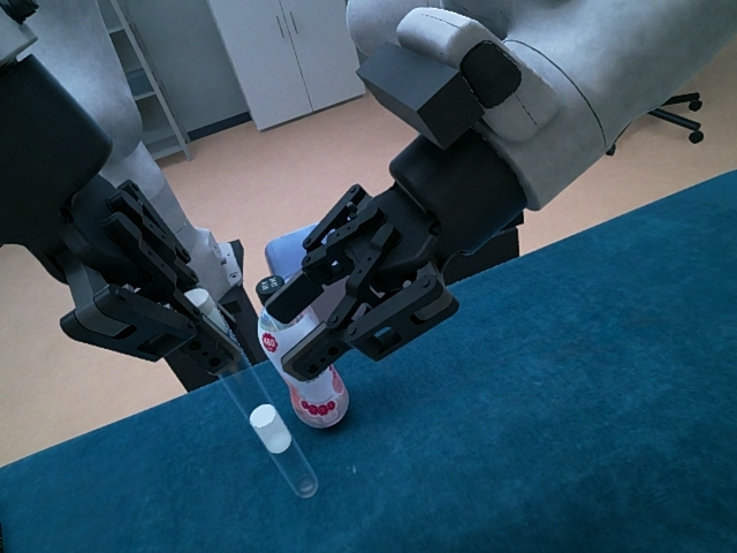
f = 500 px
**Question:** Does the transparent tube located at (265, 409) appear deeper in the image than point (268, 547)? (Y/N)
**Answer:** N

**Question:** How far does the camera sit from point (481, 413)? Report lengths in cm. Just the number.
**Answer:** 57.0

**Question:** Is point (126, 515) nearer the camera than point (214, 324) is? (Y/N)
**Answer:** N

